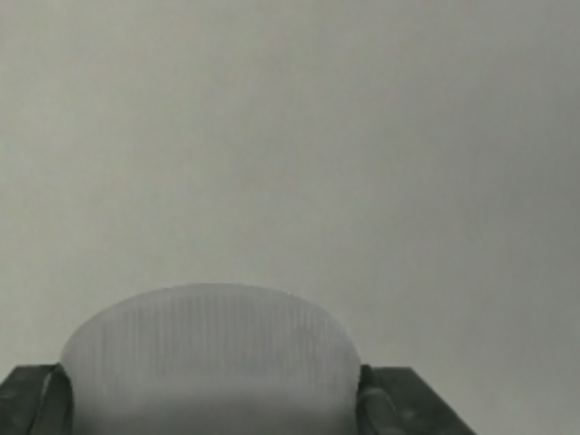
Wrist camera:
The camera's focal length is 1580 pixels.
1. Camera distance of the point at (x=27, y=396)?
The point at (x=27, y=396) sits about 13.4 cm away.
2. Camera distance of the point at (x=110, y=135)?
The point at (x=110, y=135) sits about 29.5 cm away.
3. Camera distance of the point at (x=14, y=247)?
The point at (x=14, y=247) sits about 31.0 cm away.
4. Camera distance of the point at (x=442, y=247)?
The point at (x=442, y=247) sits about 30.8 cm away.
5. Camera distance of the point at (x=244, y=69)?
The point at (x=244, y=69) sits about 28.7 cm away.
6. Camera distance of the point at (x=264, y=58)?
The point at (x=264, y=58) sits about 28.6 cm away.
